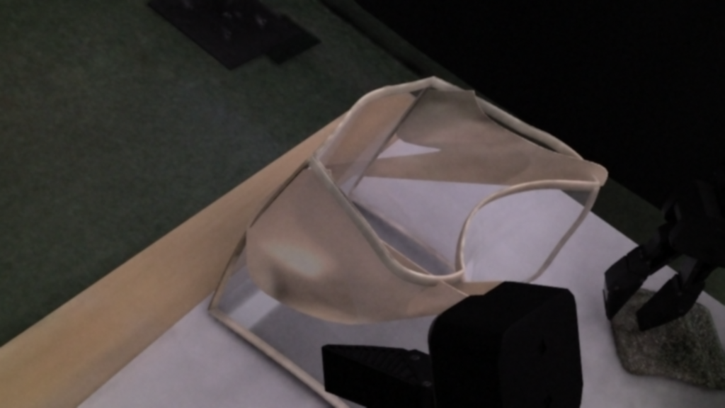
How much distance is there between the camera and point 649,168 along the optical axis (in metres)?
1.932

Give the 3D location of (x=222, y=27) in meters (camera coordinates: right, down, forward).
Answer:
(-0.351, -0.441, 2.204)

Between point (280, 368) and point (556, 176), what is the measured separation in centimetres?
31.2

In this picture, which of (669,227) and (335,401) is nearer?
(335,401)

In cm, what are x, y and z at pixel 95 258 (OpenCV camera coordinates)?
(-48.1, 9.8, 158.2)

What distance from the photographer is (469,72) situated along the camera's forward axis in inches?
82.32

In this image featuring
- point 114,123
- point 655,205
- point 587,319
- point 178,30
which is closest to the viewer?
point 587,319

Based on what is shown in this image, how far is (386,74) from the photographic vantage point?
7.725 ft

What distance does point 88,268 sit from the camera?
5.123 ft

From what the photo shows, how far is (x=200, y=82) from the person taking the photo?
203.8cm

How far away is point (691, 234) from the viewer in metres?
0.863

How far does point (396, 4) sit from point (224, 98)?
477 mm

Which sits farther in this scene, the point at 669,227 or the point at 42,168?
the point at 42,168

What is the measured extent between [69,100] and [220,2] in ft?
1.794

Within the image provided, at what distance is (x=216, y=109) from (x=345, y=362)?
1593 mm

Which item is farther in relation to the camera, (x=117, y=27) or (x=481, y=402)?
(x=117, y=27)

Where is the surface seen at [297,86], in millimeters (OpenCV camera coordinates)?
(-160, -289, 2168)

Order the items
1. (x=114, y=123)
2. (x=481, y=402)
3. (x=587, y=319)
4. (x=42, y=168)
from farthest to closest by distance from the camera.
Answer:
(x=114, y=123) → (x=42, y=168) → (x=587, y=319) → (x=481, y=402)

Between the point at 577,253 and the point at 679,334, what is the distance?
149 mm

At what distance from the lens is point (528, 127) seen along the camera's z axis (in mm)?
817

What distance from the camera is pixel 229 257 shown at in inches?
34.87

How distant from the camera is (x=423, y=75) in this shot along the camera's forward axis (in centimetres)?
242.1

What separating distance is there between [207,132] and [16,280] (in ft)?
1.898
